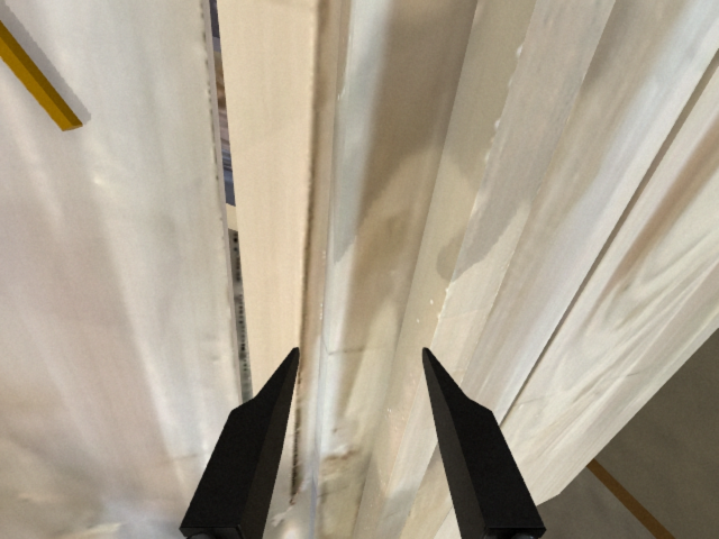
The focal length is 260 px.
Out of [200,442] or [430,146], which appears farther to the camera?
[200,442]

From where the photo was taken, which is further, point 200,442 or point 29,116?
point 200,442

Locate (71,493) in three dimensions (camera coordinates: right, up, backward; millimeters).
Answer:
(-189, -147, -173)

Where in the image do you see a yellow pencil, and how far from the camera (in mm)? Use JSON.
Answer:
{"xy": [36, 84], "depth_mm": 86}

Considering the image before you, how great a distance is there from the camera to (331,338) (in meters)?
0.157

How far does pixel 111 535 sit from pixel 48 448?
0.370 ft

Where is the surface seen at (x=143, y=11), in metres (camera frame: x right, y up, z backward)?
(-0.074, 0.088, -0.090)

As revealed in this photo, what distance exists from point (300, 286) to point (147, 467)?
0.172 meters

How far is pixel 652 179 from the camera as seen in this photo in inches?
7.63

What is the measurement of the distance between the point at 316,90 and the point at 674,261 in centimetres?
37.3

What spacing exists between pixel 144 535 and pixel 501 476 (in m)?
0.309

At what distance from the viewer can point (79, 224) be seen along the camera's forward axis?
111 mm

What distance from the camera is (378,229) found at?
0.441 ft

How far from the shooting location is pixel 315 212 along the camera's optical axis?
141 mm

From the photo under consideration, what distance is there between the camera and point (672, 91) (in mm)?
161

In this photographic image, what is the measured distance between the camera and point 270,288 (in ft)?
0.499

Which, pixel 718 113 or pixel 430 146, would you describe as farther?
pixel 718 113

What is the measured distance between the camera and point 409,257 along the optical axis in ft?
0.491

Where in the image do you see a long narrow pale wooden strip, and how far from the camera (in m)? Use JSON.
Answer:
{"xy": [506, 72], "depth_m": 0.093}
